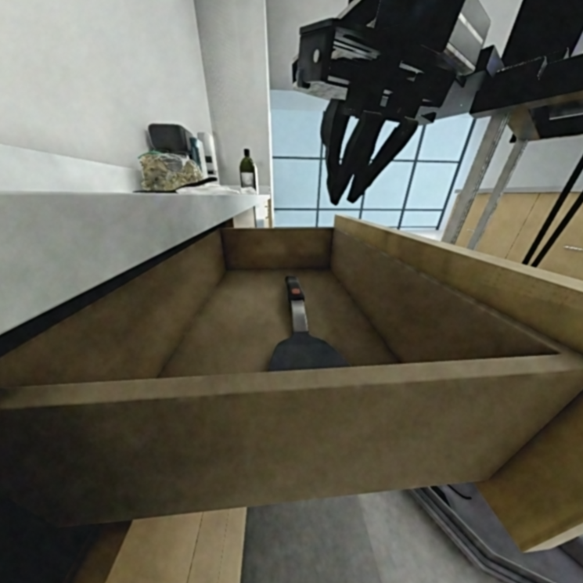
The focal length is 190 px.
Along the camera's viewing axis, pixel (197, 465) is 87 millimeters out.
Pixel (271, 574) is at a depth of 468 millimeters.
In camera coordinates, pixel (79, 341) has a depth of 113 millimeters.
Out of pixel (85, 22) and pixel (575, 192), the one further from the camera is pixel (575, 192).
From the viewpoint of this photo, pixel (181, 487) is 96 millimeters away.
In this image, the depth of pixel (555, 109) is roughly 436 millimeters.
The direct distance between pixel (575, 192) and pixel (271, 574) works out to 2169 millimeters.
